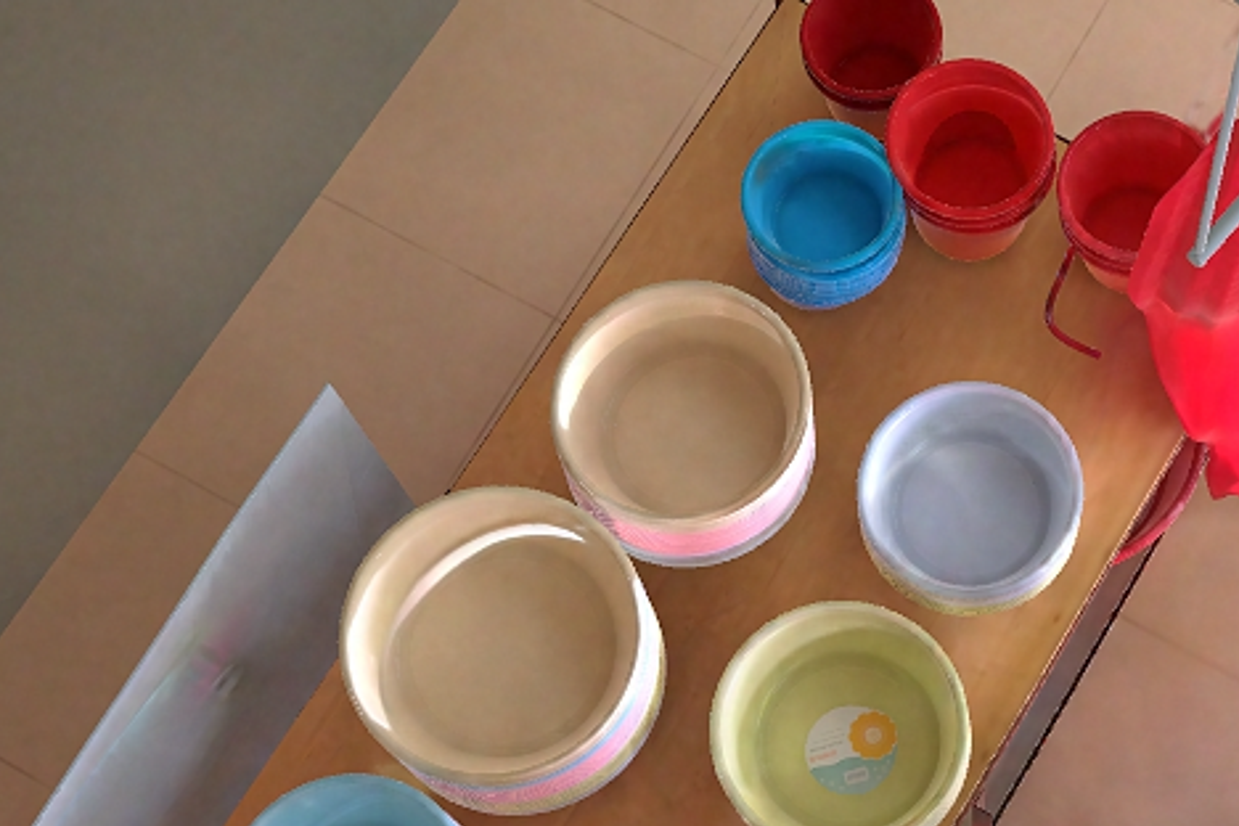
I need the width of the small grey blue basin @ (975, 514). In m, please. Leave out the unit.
0.32
